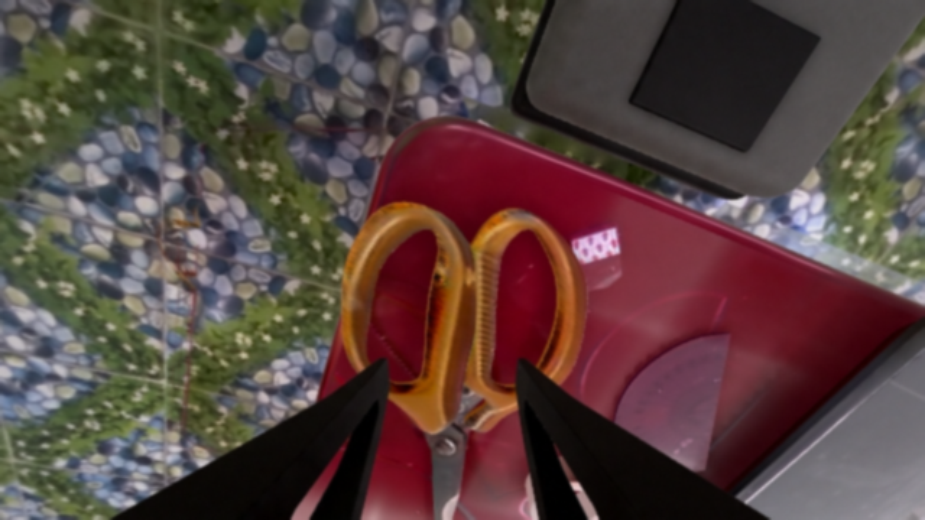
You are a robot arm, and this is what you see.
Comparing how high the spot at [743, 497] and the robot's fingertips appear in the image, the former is lower.
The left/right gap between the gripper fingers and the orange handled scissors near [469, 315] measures 0.7 centimeters right.
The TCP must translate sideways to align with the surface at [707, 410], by 14.1 centimeters right.
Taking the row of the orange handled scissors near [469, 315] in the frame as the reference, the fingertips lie below it.
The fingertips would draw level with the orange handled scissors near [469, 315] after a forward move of 1.5 centimeters.
